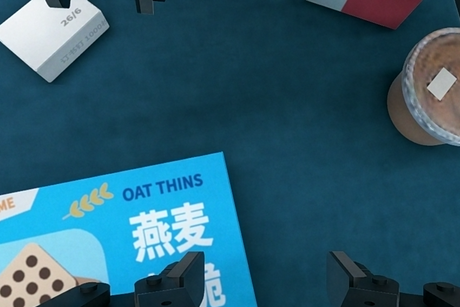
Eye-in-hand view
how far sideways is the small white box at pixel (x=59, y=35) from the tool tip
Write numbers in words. Fourteen centimetres left.
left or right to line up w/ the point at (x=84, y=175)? Left.
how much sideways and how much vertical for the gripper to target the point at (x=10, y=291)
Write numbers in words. Fourteen centimetres left and two centimetres down.
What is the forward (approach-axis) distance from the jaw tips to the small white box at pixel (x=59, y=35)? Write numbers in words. Eight centimetres.
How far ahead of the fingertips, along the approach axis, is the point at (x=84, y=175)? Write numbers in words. Eight centimetres.
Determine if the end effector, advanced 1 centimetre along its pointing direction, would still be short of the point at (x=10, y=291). Yes.
